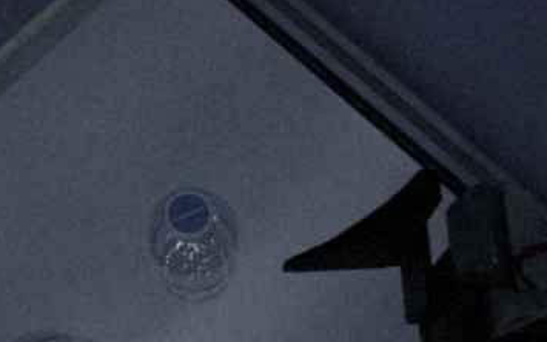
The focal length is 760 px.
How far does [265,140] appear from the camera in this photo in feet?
2.286

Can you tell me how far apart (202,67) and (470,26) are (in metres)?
0.247

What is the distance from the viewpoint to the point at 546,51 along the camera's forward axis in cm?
56.6

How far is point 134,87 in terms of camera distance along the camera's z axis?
27.65 inches

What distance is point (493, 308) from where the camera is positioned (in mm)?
369

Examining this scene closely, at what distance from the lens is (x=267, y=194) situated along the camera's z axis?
68.3 cm

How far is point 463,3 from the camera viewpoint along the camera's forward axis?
0.596 m

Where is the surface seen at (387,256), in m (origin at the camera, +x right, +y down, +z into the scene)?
(0.071, 0.053, 0.465)

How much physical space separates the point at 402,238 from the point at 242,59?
1.077 feet

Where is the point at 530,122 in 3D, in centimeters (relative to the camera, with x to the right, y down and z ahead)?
(22.3, -4.2, 65.1)

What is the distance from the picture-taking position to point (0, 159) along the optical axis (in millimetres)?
675

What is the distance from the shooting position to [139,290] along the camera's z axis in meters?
0.652

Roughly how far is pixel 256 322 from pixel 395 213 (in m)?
0.263

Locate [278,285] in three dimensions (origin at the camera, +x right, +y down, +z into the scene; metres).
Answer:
(0.004, 0.101, 0.661)

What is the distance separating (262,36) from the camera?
72.5 cm
